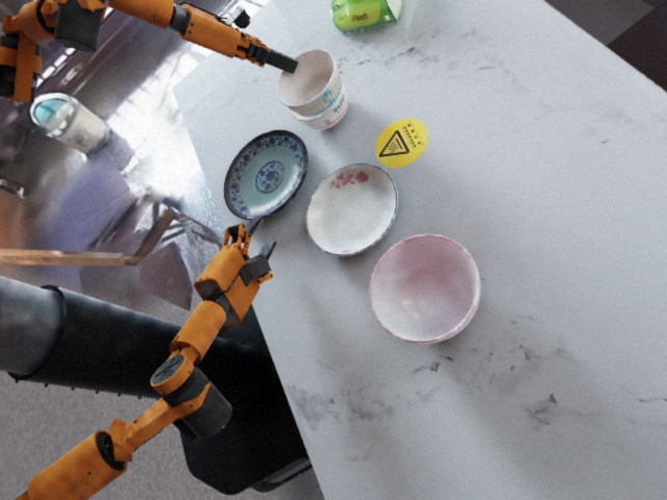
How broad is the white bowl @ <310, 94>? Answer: about 11.2 cm
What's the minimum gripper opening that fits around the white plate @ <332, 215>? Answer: about 16.9 cm
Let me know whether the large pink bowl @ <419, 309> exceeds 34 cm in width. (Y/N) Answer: N
